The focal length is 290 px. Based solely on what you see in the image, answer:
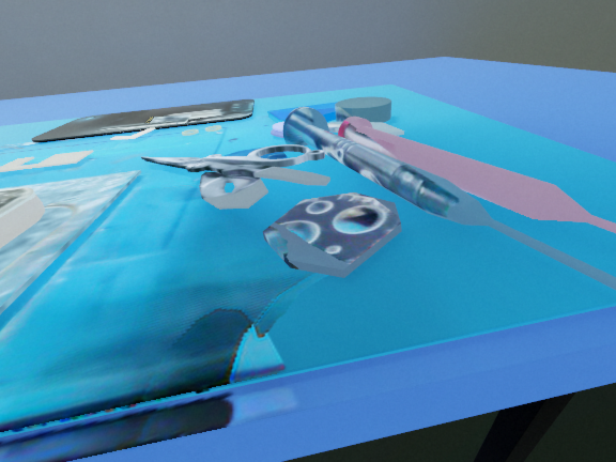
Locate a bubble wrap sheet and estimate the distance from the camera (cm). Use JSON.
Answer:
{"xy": [63, 213], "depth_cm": 10.5}

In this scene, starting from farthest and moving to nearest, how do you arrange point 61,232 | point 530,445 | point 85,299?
point 530,445, point 61,232, point 85,299

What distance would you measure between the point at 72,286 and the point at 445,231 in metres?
0.10

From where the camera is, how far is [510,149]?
0.12 m

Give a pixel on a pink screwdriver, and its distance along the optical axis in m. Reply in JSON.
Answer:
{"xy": [522, 189], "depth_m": 0.073}

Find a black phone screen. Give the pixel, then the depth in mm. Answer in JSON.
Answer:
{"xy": [241, 106], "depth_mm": 241}

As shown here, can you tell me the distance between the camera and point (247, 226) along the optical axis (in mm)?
90

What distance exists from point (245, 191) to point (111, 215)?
1.81 inches

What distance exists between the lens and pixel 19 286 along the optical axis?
0.07 meters

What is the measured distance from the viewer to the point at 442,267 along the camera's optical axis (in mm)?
65

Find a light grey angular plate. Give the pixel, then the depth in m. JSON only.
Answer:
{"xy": [15, 165], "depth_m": 0.158}

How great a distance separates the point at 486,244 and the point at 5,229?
0.430 feet

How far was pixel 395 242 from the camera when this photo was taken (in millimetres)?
75

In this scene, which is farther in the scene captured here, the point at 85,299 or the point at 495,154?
the point at 495,154

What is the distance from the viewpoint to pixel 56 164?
154 mm

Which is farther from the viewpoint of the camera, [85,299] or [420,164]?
[420,164]

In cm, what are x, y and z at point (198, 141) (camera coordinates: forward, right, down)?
(17.4, -6.2, -5.2)

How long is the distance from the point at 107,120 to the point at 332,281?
0.836ft

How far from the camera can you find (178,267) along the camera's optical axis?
77 mm

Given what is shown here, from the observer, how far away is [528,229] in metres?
0.07

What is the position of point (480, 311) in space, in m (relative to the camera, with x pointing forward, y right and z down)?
(0.054, 0.033, 0.015)

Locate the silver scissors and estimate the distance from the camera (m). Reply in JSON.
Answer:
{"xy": [222, 165], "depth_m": 0.123}
